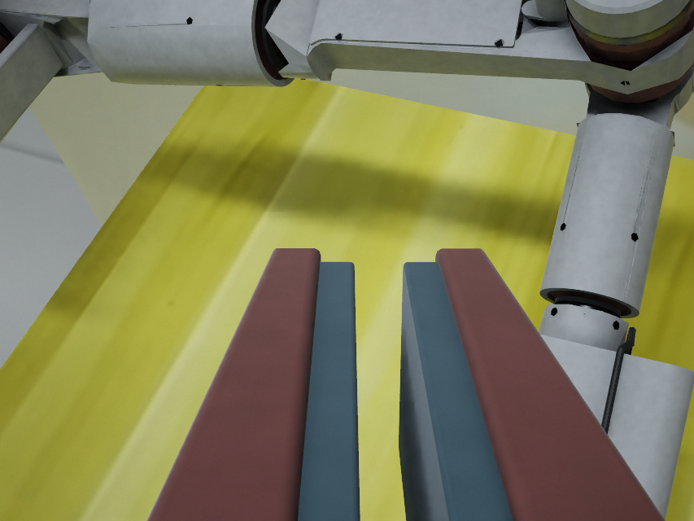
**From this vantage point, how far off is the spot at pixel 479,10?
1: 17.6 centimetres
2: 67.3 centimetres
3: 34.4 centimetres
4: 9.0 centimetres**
3

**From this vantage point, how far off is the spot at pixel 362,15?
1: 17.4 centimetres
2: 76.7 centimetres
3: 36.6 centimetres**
3

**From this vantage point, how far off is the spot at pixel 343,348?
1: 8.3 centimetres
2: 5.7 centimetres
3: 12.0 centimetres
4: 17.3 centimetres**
2

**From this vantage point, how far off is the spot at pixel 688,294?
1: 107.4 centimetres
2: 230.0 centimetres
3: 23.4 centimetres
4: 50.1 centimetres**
4

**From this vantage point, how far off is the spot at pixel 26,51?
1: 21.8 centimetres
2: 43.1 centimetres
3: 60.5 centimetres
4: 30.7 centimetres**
2

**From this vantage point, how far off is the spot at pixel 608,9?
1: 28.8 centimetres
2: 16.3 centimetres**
1

